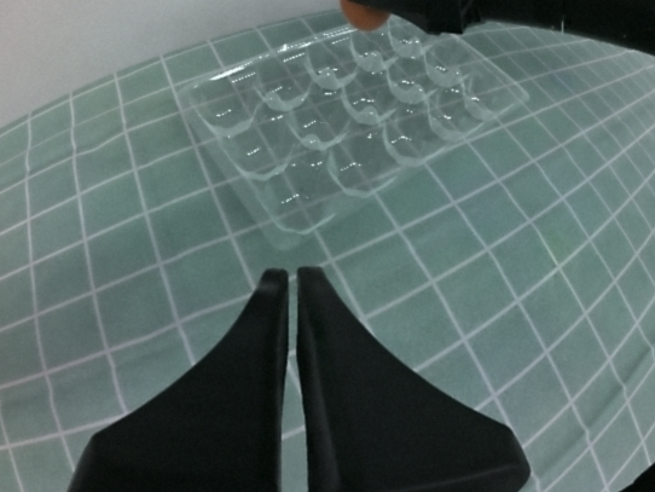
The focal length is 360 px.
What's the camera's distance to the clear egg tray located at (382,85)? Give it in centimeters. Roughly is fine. 26 centimeters.
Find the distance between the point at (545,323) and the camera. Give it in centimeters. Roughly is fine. 20 centimeters.
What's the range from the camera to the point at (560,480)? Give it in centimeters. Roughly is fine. 16 centimeters.
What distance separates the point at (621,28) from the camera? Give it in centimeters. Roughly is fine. 12 centimeters.
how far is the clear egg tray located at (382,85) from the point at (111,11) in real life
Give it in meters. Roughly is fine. 0.23 meters.
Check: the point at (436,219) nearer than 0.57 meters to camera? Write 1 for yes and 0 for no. 1
